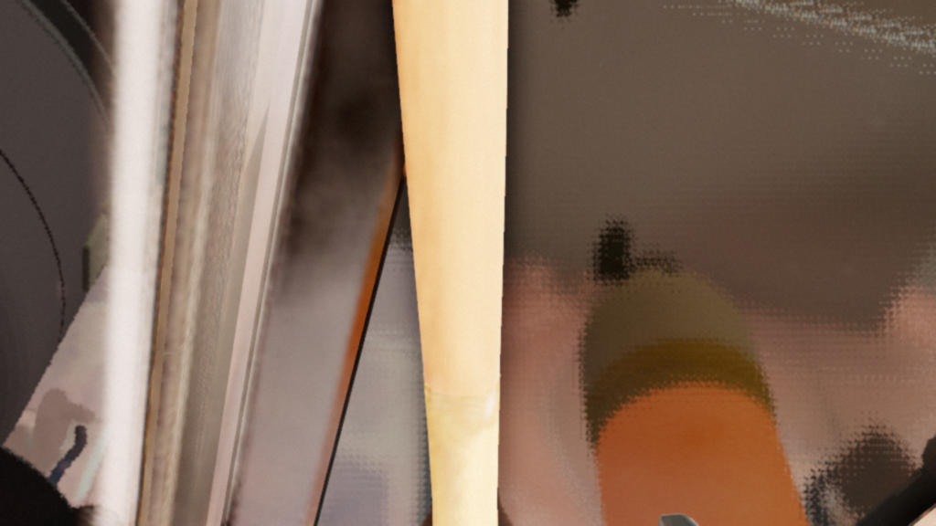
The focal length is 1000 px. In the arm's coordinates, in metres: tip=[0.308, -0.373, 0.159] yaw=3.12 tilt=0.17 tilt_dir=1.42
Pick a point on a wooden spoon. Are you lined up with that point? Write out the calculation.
Wooden spoon: at (465, 426)
Where the gripper would land: (479, 228)
Gap right in the picture: about -0.005 m
Gap up in the picture: about -0.047 m
Picture right, in the arm's axes = (cos(yaw), sin(yaw)) = (cos(3.12), sin(3.12)) = (-1.000, 0.022)
Picture up, in the arm's axes = (-sin(yaw), cos(yaw)) = (-0.022, -1.000)
Move = gap right * picture right + gap up * picture up = -0.005 * (-1.000, 0.022) + (-0.047) * (-0.022, -1.000) = (0.006, 0.047) m
Target = tip + move = (0.308, -0.373) + (0.006, 0.047) = (0.314, -0.326) m
Distance to move = sqrt(0.006^2 + 0.047^2) = 0.047 m
Lined up (within 0.02 m)? 0.047 >= 0.02, so no
